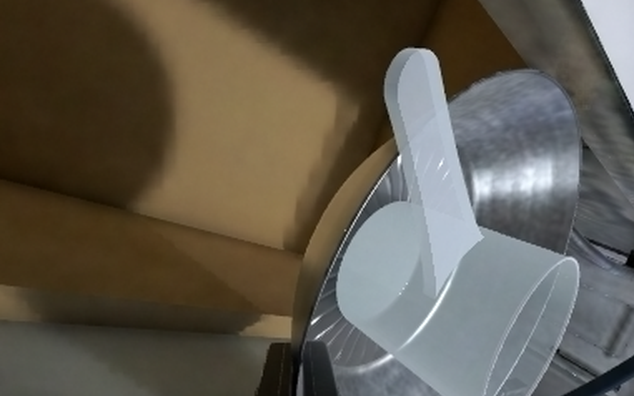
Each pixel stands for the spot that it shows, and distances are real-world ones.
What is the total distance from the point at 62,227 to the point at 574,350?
3.844 ft

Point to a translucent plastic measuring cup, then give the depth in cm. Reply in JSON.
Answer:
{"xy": [450, 277], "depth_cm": 10.4}

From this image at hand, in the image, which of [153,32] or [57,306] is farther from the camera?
[153,32]

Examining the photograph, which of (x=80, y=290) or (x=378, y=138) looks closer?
(x=80, y=290)

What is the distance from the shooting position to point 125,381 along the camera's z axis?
0.444 ft

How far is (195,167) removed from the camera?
283mm

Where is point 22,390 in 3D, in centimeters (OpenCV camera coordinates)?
(-7.9, 5.1, 11.3)

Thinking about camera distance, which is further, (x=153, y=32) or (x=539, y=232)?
(x=153, y=32)

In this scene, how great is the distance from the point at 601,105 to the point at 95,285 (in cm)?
20.6

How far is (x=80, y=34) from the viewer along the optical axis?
0.218m

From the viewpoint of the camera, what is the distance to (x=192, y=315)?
181mm

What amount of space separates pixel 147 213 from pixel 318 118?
144 mm

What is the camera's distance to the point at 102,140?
24.2cm

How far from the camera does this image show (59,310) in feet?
0.477

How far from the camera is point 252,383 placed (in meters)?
0.168

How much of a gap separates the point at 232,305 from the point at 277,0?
7.67 inches

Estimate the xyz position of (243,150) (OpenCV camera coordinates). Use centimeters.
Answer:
(-5.2, -3.3, 30.2)

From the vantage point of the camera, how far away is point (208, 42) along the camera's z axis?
0.854ft
